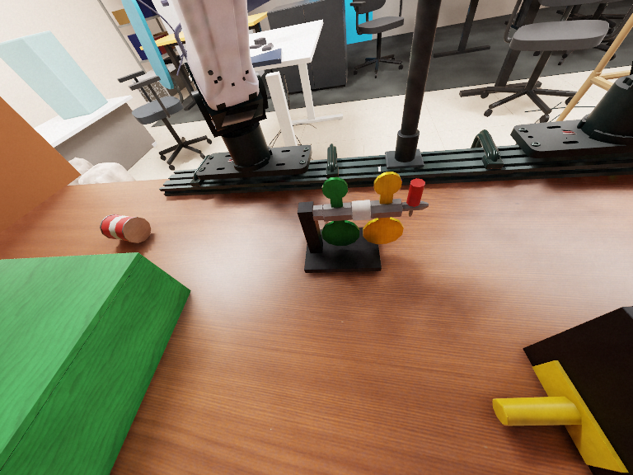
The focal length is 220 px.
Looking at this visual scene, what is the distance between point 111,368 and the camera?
0.622 feet

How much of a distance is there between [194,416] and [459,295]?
28.1 centimetres

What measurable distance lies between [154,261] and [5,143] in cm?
46.3

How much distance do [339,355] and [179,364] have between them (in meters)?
0.170

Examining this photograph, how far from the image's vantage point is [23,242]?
421mm

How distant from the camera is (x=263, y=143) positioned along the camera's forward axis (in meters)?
0.349

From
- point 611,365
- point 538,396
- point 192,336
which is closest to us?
point 611,365

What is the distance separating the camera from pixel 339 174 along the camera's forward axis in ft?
1.184

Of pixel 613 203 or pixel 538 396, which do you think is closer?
pixel 538 396

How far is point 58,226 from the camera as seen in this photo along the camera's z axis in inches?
17.14

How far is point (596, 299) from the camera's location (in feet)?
0.674

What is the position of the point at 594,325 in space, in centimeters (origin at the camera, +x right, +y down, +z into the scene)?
(16.7, 5.3, 13.2)

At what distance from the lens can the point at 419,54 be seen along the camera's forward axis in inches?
9.77

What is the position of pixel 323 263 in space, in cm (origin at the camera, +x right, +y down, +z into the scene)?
(0.9, 3.2, 26.9)

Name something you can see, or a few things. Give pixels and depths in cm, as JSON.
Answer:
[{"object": "yellow handle", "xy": [558, 387], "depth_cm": 15.7}, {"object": "pin", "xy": [416, 185], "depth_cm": 19.5}, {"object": "can", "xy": [115, 225], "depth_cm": 33.9}, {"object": "yellow paddle", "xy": [374, 230], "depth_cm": 24.8}, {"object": "green paddle", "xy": [330, 186], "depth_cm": 20.4}]

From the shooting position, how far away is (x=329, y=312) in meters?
0.239

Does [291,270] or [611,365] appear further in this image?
[291,270]

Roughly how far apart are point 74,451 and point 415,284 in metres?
0.319
